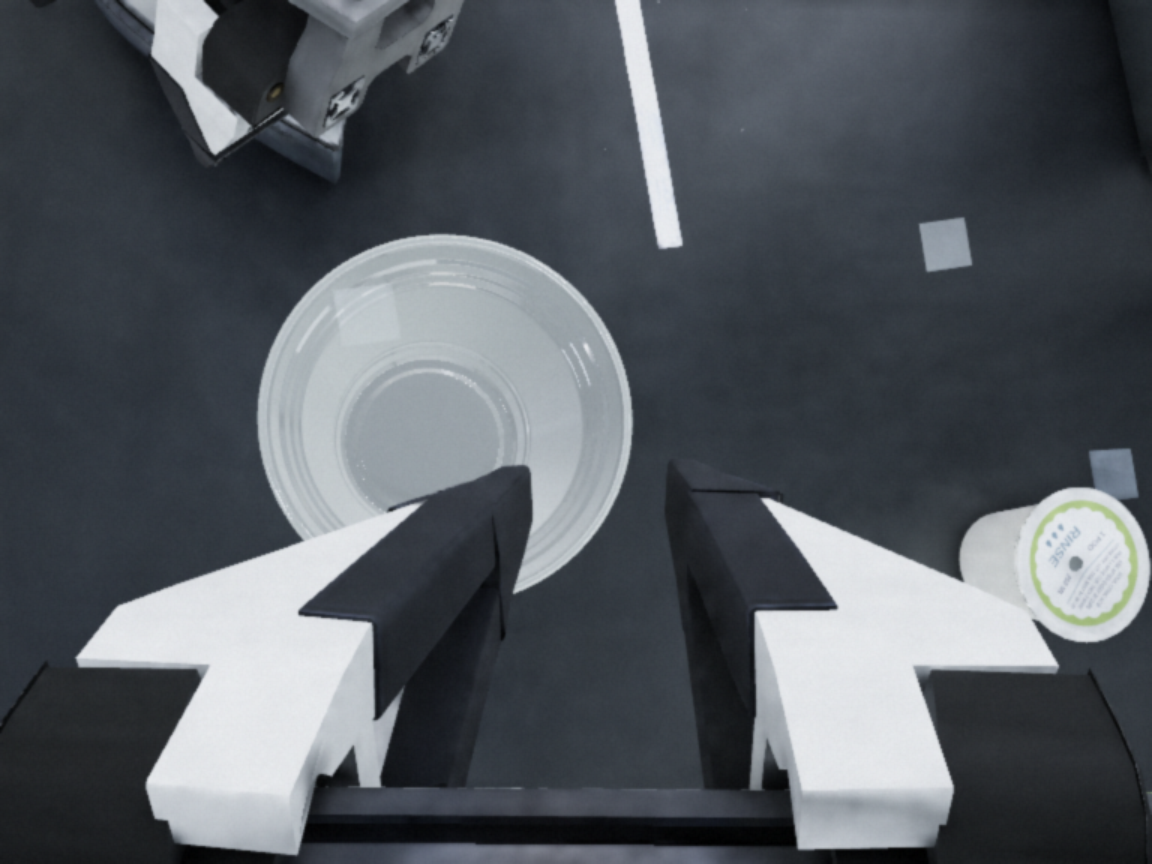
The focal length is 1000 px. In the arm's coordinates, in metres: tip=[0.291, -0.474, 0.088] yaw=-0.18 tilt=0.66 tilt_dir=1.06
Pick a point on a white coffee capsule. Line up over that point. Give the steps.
White coffee capsule: at (1074, 548)
Where the gripper would land: (480, 531)
Error right in the image: about 0.195 m
Error up in the image: about -0.004 m
Image right, in the arm's axes = (cos(yaw), sin(yaw)) = (cos(-0.18), sin(-0.18)) = (0.984, -0.179)
Image up, in the arm's axes = (-sin(yaw), cos(yaw)) = (0.179, 0.984)
Move = error right * image right + error up * image up = 0.195 * (0.984, -0.179) + (-0.004) * (0.179, 0.984) = (0.191, -0.039) m
Target = tip + move = (0.291, -0.474) + (0.191, -0.039) = (0.482, -0.513) m
Distance to move = sqrt(0.191^2 + (-0.039)^2) = 0.195 m
Lined up to begin with (within 0.02 m)? 0.195 >= 0.02, so no
